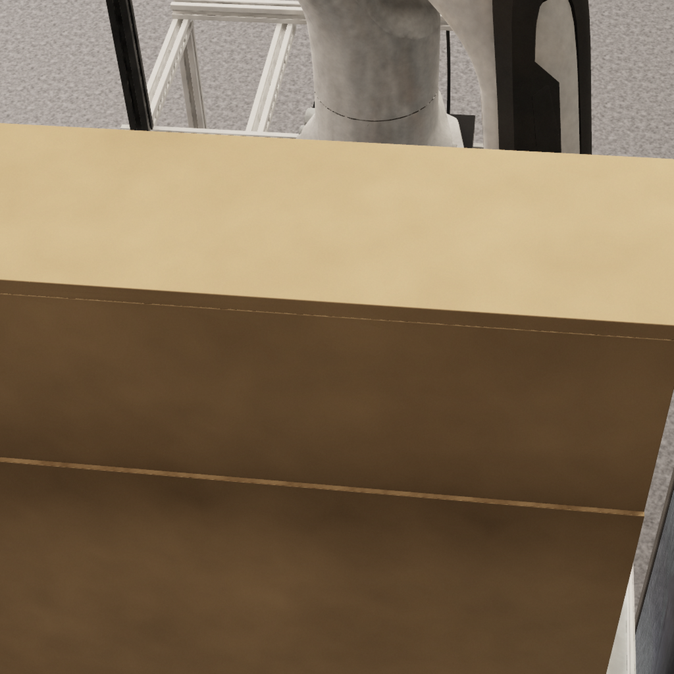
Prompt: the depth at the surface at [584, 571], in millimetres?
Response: 665 millimeters

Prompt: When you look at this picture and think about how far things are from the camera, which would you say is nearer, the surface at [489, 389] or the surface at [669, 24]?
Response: the surface at [489, 389]

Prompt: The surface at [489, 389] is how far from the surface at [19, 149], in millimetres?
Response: 262 millimeters

